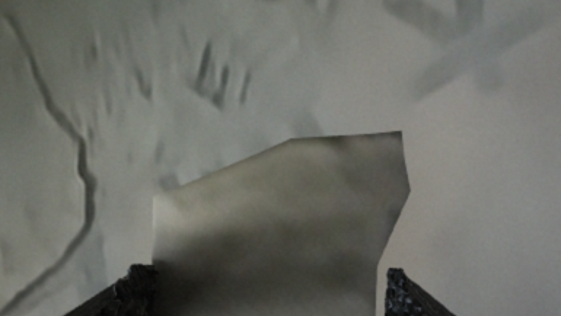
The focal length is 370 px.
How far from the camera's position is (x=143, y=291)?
88 mm

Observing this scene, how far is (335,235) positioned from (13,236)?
0.187m

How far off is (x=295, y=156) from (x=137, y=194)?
0.137 m

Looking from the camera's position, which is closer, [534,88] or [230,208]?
[230,208]

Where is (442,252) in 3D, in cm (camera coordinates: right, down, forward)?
(9.1, 5.3, 20.0)

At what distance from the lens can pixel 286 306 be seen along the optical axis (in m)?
0.095

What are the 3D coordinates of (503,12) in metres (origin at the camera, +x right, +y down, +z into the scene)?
(0.123, -0.080, 0.194)

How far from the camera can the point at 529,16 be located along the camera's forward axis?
194 mm

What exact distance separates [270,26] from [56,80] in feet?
0.384

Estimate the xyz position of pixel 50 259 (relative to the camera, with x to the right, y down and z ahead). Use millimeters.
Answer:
(-121, 54, 200)

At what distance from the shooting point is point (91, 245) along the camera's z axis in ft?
0.668

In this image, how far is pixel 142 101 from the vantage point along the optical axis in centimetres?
19.8

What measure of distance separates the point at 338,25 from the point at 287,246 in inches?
5.59

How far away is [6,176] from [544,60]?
298mm

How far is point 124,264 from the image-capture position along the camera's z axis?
205 millimetres

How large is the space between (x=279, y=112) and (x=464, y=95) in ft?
0.339

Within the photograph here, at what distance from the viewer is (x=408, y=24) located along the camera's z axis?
196 mm

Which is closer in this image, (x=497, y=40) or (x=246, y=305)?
(x=246, y=305)

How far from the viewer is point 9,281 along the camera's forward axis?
19.9 centimetres

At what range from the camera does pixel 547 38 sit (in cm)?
19.4

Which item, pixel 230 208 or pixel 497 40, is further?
pixel 497 40
